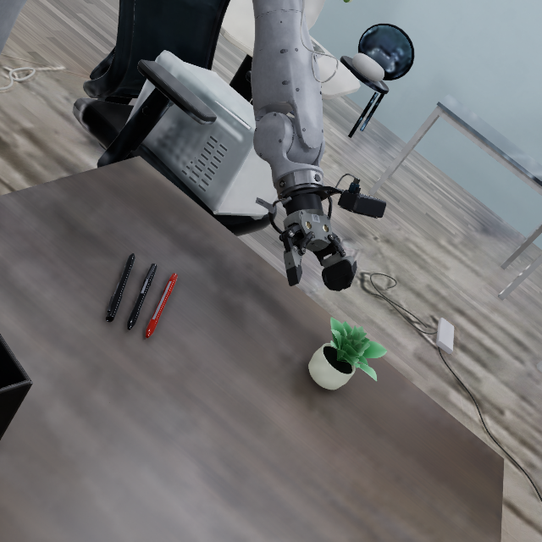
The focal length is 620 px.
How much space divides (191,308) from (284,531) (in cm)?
32.4

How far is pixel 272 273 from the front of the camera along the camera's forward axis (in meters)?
1.05

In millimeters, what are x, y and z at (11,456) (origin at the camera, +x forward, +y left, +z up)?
(549, 232, -165)

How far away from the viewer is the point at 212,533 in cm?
60.6

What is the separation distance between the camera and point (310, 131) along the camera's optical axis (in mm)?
951

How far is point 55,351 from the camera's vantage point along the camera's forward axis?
26.13 inches

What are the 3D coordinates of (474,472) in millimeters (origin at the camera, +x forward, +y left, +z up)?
(951, -315, -311)

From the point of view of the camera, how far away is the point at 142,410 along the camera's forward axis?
672 mm

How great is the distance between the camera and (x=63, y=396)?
626mm

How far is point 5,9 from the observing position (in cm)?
62.4

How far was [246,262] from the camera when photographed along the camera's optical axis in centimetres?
103.0

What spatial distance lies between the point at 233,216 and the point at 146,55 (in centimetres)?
55.5

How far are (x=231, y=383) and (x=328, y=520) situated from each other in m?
0.20

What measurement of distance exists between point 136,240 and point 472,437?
635mm

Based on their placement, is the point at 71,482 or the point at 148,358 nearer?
the point at 71,482

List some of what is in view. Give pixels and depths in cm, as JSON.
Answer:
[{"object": "black pen", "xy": [130, 319], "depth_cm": 75.3}, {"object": "red pen", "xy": [171, 283], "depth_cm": 85.2}, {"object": "green plant", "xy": [346, 354], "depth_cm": 85.2}]

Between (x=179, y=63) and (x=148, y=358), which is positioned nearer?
(x=148, y=358)
